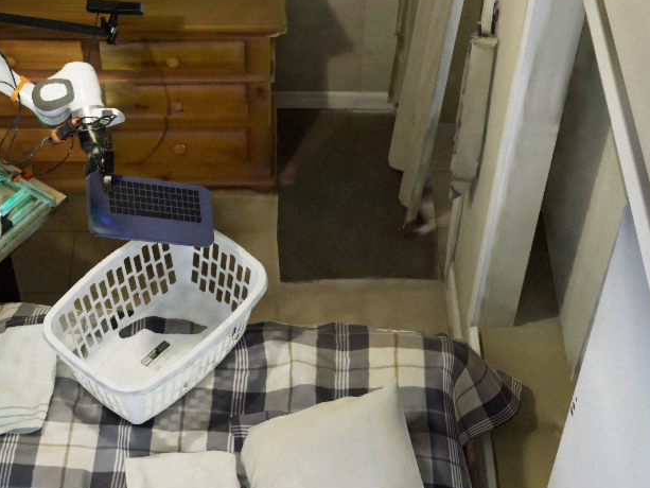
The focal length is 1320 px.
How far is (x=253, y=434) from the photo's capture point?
348.5 cm

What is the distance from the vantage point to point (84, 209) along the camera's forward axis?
16.783 feet

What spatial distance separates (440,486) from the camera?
3.507 metres

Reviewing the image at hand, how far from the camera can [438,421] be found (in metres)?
3.630

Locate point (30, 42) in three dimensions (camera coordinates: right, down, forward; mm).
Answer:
(-1025, -698, 4592)

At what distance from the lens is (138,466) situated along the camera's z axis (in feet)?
11.583

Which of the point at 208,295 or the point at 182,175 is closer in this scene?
the point at 208,295

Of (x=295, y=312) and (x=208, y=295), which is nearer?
(x=208, y=295)

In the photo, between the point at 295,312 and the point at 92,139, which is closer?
the point at 92,139

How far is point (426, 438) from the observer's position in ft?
11.742

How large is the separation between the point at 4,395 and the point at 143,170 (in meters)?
1.616

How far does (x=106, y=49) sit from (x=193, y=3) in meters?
0.343

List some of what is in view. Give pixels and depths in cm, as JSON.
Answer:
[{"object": "chest drawer", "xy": [225, 57], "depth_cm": 466.3}, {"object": "white pillow", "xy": [323, 467], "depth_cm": 326.2}, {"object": "keyboard", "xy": [185, 203], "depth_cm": 355.3}, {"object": "white folded towel", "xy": [19, 406], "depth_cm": 361.2}, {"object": "white laundry basket", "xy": [137, 362], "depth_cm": 376.9}]

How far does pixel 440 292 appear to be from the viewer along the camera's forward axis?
488.8 centimetres

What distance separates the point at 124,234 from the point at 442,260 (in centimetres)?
186.3

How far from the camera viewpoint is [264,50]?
15.270 ft

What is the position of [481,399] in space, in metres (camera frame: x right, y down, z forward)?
(0.466, 0.462, 3.925)

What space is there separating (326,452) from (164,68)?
1.892 metres
